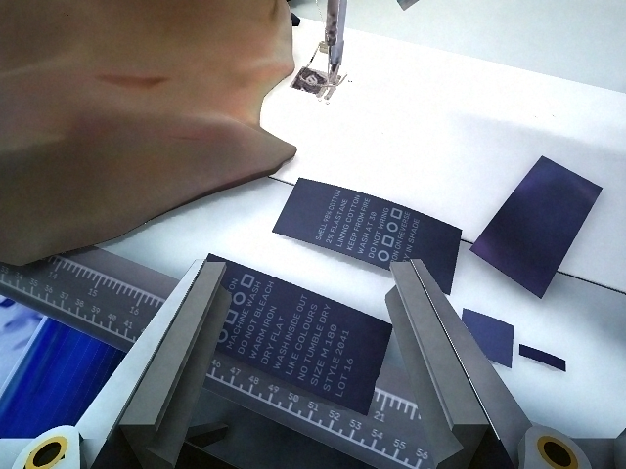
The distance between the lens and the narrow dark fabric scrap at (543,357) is 13.8 cm.
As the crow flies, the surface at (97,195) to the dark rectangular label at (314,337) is 14.3 cm.
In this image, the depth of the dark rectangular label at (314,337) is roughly 13.7 cm.
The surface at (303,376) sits 13.2 cm from the camera.
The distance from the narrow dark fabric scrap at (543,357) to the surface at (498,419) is 9.9 cm.
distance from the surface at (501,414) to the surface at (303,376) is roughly 8.3 cm
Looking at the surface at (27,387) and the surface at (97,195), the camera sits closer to the surface at (97,195).
